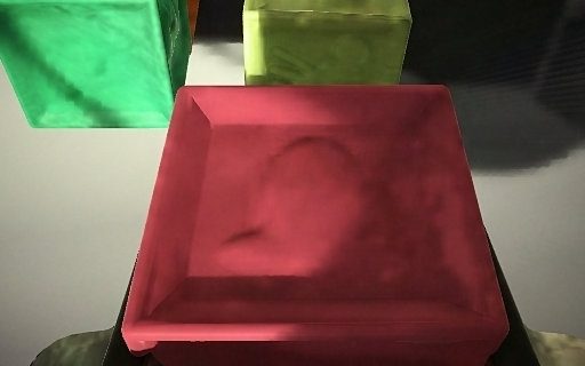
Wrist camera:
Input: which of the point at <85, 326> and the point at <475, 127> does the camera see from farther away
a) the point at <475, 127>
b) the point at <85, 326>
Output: b
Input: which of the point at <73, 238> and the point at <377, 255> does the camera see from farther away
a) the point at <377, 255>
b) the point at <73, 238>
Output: b
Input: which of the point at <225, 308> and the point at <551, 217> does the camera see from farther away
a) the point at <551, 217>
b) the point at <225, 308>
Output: a
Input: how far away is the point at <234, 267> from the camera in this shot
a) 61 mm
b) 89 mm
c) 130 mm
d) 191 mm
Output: b
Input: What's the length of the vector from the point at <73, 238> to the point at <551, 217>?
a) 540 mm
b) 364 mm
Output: b
